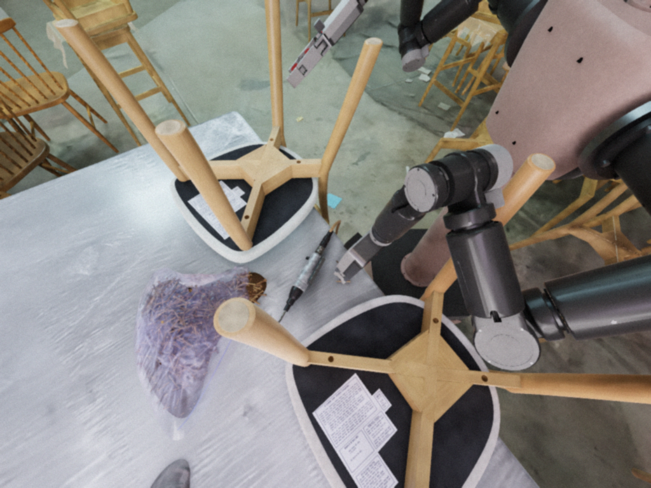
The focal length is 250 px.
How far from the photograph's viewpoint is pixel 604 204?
3.708 feet

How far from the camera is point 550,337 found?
33.2 centimetres

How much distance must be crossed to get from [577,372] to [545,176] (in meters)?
1.57

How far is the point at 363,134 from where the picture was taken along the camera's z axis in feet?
7.06

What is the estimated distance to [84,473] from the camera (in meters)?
0.54

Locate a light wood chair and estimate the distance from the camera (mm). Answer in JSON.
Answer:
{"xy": [250, 178], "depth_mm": 783}

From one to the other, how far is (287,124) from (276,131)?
1476mm

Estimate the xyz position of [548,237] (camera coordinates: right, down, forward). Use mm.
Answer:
(1235, -37, 1379)

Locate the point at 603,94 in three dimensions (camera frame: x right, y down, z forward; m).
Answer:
(0.417, -0.223, 0.374)

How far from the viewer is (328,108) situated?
2.31 metres

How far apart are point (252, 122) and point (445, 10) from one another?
1.85 metres

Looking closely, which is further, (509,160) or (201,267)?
(201,267)

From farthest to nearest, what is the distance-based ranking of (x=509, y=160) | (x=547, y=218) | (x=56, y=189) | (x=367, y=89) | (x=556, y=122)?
1. (x=367, y=89)
2. (x=547, y=218)
3. (x=56, y=189)
4. (x=556, y=122)
5. (x=509, y=160)

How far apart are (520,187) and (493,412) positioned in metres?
0.49

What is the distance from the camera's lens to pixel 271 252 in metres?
0.79

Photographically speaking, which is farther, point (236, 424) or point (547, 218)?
point (547, 218)

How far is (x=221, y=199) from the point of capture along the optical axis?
0.49m

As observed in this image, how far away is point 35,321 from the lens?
68.1cm
